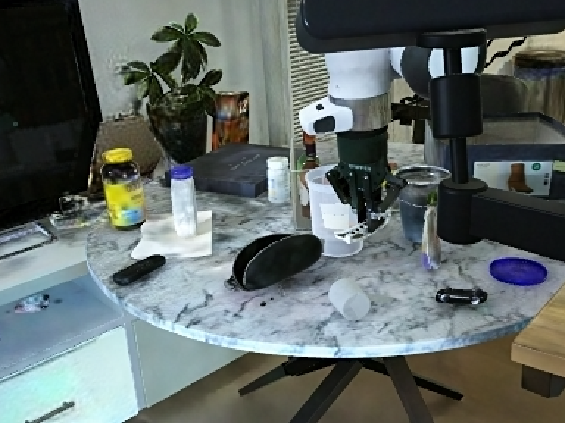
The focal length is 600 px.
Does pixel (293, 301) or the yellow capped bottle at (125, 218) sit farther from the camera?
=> the yellow capped bottle at (125, 218)
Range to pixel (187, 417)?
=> 1.77 metres
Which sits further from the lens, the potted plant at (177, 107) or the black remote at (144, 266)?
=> the potted plant
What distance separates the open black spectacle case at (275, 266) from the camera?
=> 0.92 metres
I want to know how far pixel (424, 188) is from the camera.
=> 1.05 metres
